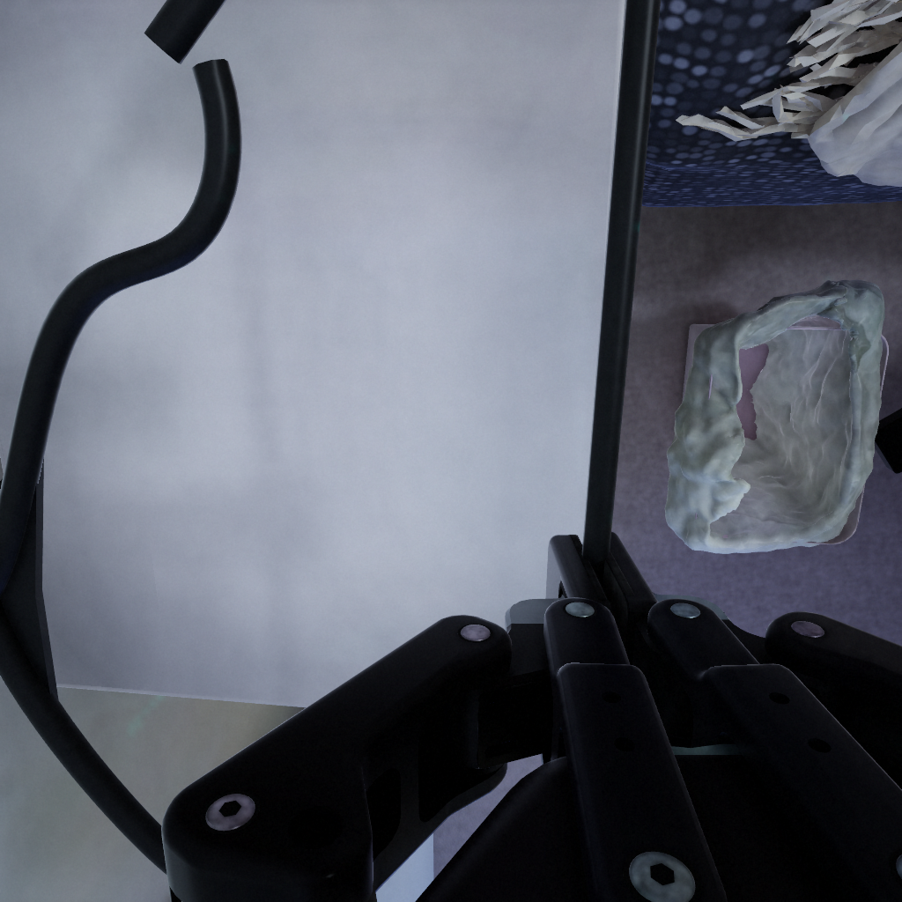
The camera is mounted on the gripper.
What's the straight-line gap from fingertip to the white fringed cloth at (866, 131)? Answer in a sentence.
It measures 14.2 inches.
